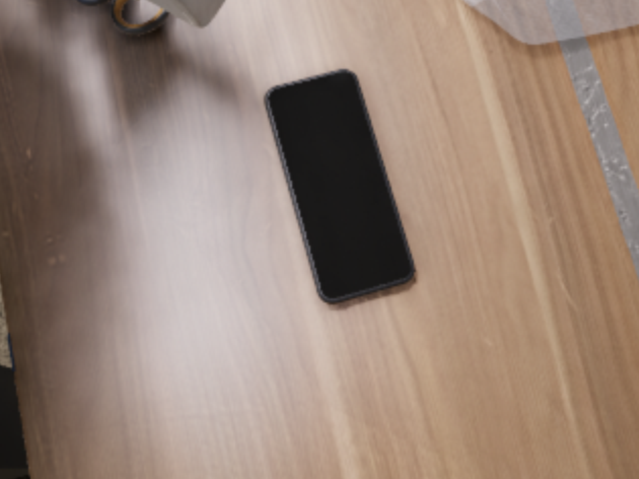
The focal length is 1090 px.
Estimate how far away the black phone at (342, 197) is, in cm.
85.3
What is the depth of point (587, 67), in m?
0.888
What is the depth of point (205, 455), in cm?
78.2
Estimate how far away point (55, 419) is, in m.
0.781
